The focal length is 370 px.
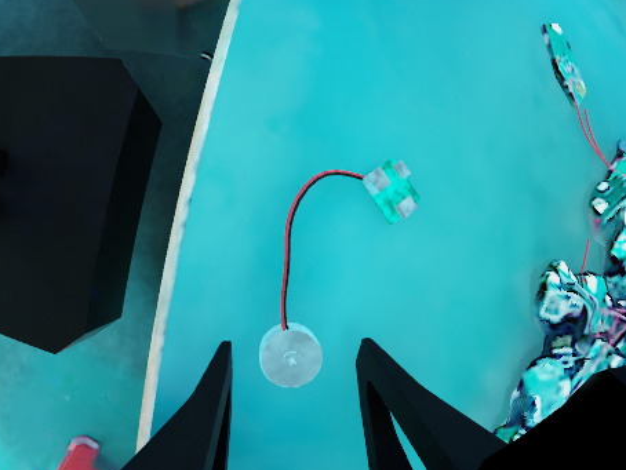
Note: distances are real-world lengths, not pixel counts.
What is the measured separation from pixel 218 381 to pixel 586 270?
19.6 cm

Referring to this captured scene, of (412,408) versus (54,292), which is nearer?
(412,408)

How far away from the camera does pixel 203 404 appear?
0.266 ft

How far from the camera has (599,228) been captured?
0.165 metres

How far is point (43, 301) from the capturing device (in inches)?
22.26

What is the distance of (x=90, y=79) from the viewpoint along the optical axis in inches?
23.72

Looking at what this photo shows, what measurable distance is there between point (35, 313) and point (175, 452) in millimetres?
713

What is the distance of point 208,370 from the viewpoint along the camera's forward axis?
9.8 cm

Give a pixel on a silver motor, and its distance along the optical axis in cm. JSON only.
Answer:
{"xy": [293, 348], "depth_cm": 13.4}

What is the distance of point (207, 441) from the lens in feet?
0.223

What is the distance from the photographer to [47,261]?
0.572m

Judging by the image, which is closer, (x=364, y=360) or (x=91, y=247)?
(x=364, y=360)

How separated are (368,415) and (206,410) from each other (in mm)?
59

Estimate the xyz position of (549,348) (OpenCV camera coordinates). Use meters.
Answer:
(0.121, 0.055, 0.157)

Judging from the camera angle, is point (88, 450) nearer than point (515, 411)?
No

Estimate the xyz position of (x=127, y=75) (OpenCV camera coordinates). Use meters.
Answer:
(-0.351, -0.317, 0.616)

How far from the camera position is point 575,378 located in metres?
0.142
